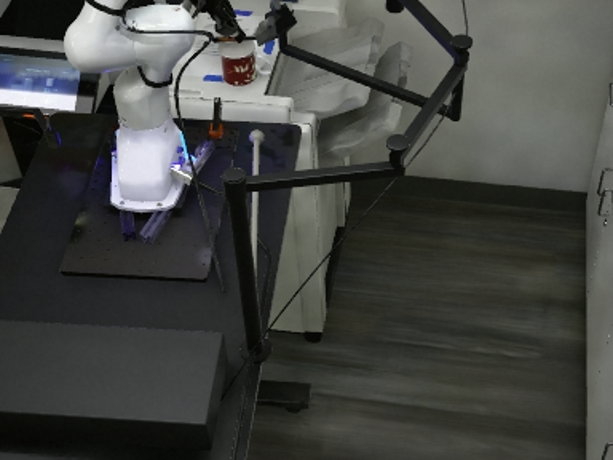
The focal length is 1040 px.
The range from the camera to the cabinet door near (607,256) is 2.87m.
The distance from the cabinet door near (607,256) to the surface at (118,265) is 1.43m.
A string stretched from the surface at (510,249) to the surface at (444,11) would measure 0.87m.
The distance between the lens and the surface at (609,23) is 3.06m.
